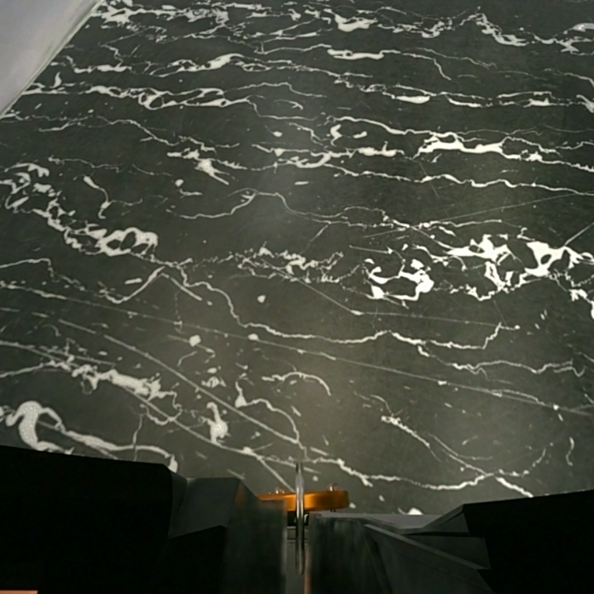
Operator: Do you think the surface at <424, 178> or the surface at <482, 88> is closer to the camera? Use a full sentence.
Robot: Between the surface at <424, 178> and the surface at <482, 88>, the one closer to the camera is the surface at <424, 178>.
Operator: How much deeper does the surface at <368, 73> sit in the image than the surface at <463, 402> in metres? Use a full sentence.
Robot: The surface at <368, 73> sits deeper in the scene than the surface at <463, 402>, by 0.147 m.
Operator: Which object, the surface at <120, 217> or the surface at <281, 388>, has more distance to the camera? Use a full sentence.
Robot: Between the surface at <120, 217> and the surface at <281, 388>, the one lying at greater depth is the surface at <120, 217>.
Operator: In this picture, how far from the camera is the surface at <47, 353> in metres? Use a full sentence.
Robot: In this image, the depth of the surface at <47, 353> is roughly 0.252 m.
